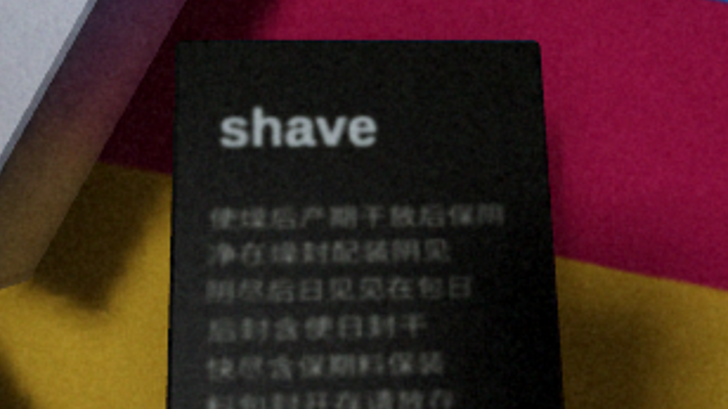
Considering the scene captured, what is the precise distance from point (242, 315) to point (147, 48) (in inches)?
2.03

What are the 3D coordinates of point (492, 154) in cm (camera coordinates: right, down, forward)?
(1.3, -0.5, 9.5)

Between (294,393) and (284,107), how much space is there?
29 mm

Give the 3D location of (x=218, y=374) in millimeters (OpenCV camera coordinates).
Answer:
(-14, 16, 90)

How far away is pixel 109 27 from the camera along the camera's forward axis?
4.20 inches

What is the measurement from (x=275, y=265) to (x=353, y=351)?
0.037 ft

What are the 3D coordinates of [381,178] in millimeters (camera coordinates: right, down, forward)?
(2, -3, 94)

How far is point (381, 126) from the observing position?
0.095 meters

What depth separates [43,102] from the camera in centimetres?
9.9

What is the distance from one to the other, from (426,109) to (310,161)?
0.043 ft

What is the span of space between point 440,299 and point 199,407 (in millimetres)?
26

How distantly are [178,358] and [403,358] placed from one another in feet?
0.071

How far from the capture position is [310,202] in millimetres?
94

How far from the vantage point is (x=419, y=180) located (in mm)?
94

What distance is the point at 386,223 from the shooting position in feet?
0.306

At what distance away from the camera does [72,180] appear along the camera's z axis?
0.127m

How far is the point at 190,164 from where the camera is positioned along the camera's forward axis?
0.094 metres

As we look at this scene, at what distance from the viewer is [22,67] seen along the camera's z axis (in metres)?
0.097
